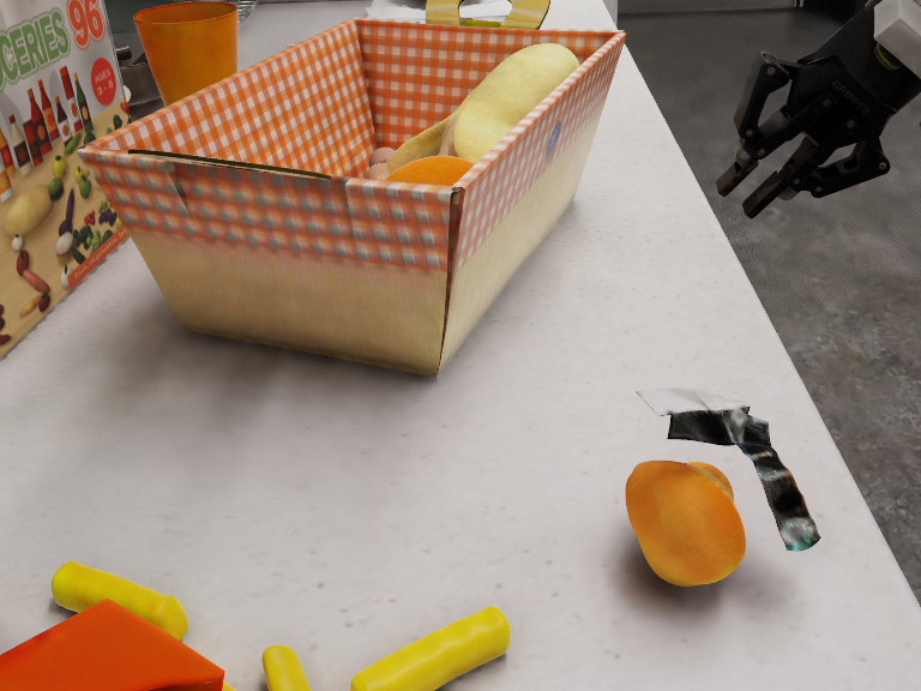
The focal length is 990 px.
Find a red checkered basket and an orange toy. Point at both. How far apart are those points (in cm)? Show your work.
Red checkered basket: pixel (386, 281), depth ≈ 41.5 cm
Orange toy: pixel (693, 527), depth ≈ 30.0 cm
Gap across the image ≈ 13.0 cm
Depth gap = 41.5 − 30.0 = 11.5 cm
Distance = √(gap across the image² + depth gap²) = √(13.0² + 11.5²) = 17.4 cm
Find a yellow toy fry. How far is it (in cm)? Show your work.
Position in the image: (286, 670)
Edge pixels: (265, 674), (301, 665)
Size in the image = √((301 − 265)² + (674 − 665)²) = 37 px
Real size ≈ 1.1 cm
Depth = focal length × real size / size in the image = 990 × 1.1 / 37 = 29.4 cm
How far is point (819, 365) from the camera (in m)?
2.08
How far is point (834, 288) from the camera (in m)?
2.37
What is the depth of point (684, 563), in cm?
30.4
